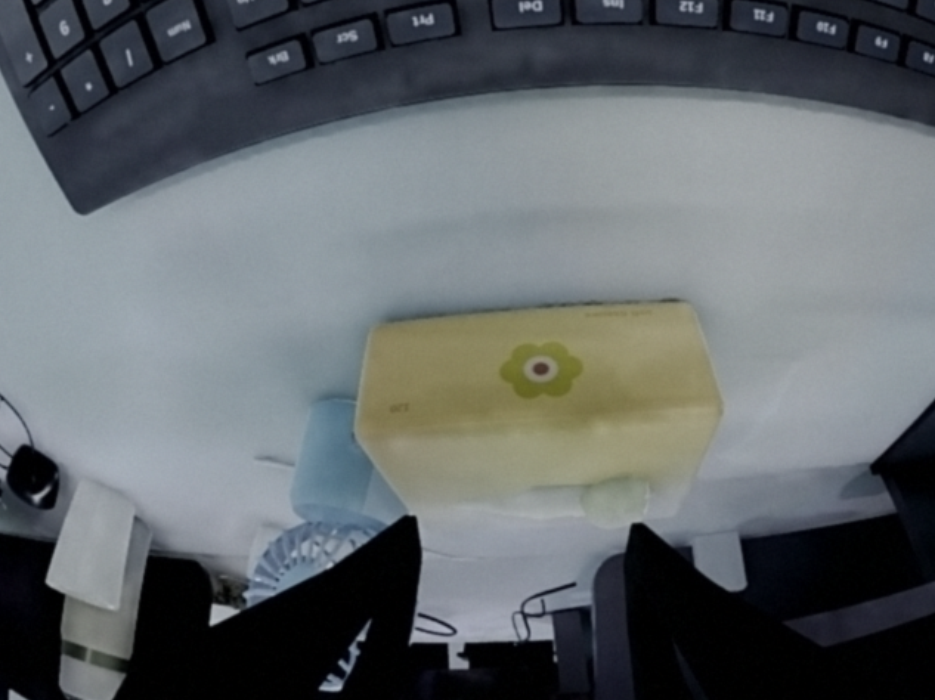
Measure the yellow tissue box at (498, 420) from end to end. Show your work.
Actual size: about 12.5 cm
Endpoints: (354, 427), (723, 411)
Size in pixels = sqrt((723 - 354)^2 + (427 - 411)^2) = 369 px
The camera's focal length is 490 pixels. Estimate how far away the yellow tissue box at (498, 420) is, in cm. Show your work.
Depth = focal length * actual size / size in pixels = 490 * 12.5 / 369 = 16.6 cm
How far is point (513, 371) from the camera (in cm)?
16.4
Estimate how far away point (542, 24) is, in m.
0.08
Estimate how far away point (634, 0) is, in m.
0.08
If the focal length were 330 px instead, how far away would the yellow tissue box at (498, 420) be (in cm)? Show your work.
Depth = focal length * actual size / size in pixels = 330 * 12.5 / 369 = 11.2 cm
